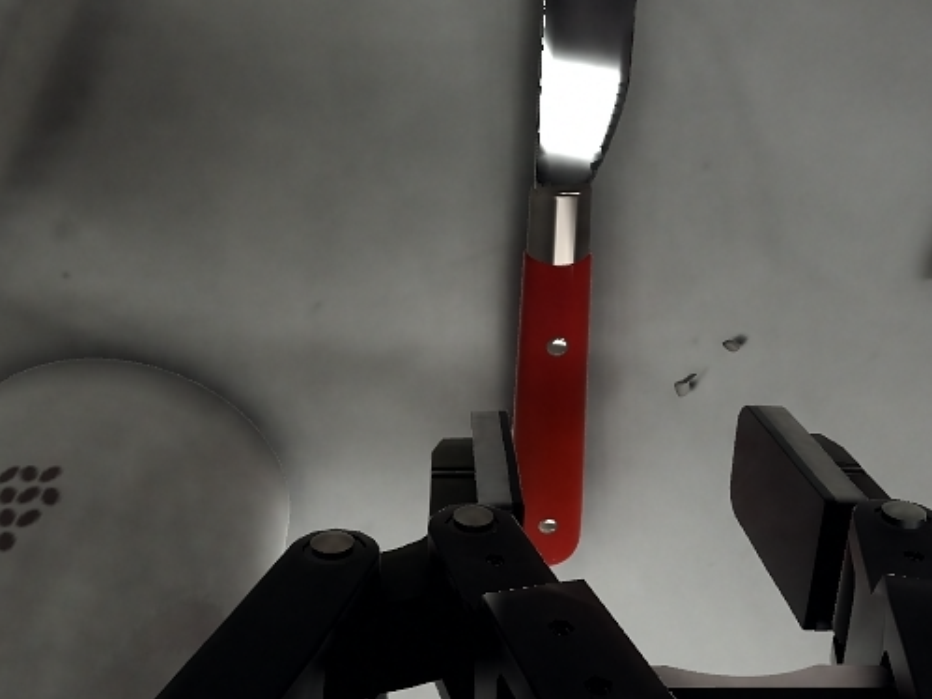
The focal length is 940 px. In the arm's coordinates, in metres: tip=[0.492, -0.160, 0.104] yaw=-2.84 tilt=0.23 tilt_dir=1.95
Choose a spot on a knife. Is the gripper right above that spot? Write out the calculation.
Knife: at (579, 62)
Going straight down, the gripper lands at: (588, 347)
Gap right in the picture ≈ -0.006 m
Gap up in the picture ≈ 0.059 m
Picture right, in the arm's axes = (cos(yaw), sin(yaw)) = (cos(-2.84), sin(-2.84)) = (-0.955, -0.297)
Picture up, in the arm's axes = (-sin(yaw), cos(yaw)) = (0.297, -0.955)
Move = gap right * picture right + gap up * picture up = -0.006 * (-0.955, -0.297) + 0.059 * (0.297, -0.955) = (0.023, -0.055) m
New position = tip + move = (0.492, -0.160) + (0.023, -0.055) = (0.515, -0.215) m
Length of the move = sqrt(0.023^2 + (-0.055)^2) = 0.060 m
Lined up (within 0.02 m)? 0.060 >= 0.02, so no
